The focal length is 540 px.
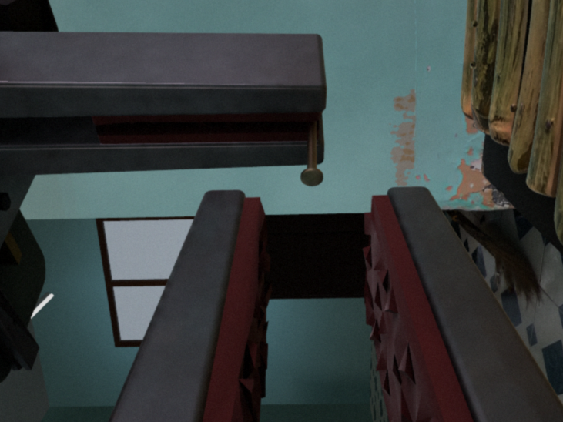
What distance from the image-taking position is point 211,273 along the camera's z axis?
5.4cm

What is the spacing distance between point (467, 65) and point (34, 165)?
290mm

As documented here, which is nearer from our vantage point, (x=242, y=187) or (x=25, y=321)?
(x=25, y=321)

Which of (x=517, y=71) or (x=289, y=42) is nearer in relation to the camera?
(x=289, y=42)

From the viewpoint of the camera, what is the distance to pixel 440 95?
100.5cm

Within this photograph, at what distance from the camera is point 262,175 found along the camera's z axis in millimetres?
1066

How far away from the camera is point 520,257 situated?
1.546m

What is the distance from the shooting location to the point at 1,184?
0.381 ft

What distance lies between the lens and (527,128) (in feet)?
0.829

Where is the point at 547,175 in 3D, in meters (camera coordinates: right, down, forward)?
(0.111, -0.015, 0.227)

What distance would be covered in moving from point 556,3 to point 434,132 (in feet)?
2.745

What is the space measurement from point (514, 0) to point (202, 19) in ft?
2.584

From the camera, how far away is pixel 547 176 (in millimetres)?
227

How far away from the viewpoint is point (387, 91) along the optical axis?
3.298ft

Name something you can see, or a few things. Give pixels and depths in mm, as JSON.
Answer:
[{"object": "small nail", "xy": [312, 172], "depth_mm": 85}, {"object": "brown straw broom", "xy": [504, 261], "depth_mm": 1641}]

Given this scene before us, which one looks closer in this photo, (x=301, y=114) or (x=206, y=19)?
(x=301, y=114)

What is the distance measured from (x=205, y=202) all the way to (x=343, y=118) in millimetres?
979

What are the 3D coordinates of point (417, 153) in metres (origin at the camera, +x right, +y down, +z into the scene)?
(0.261, -0.110, 1.043)
